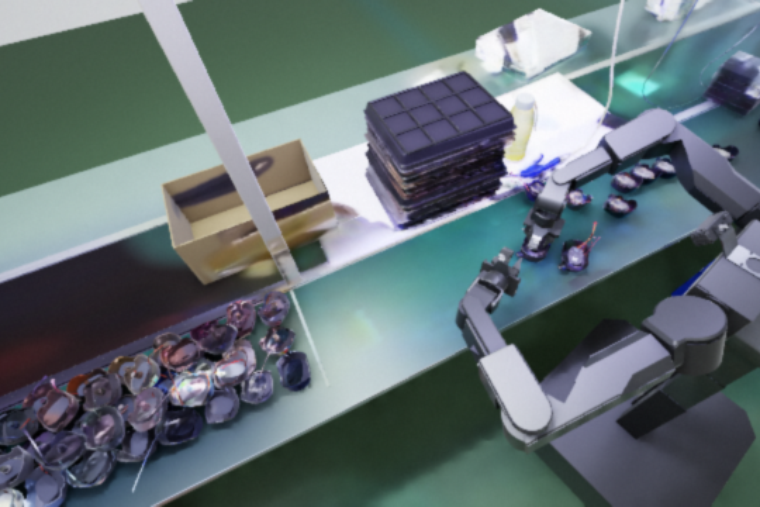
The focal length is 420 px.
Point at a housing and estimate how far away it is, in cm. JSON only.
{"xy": [140, 414], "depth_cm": 96.9}
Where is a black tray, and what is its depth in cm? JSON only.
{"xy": [406, 119], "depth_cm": 118.0}
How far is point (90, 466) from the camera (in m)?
0.95
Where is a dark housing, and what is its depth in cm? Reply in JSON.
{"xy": [289, 371], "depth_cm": 106.4}
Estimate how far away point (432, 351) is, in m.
1.11
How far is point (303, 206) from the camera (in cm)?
121.0
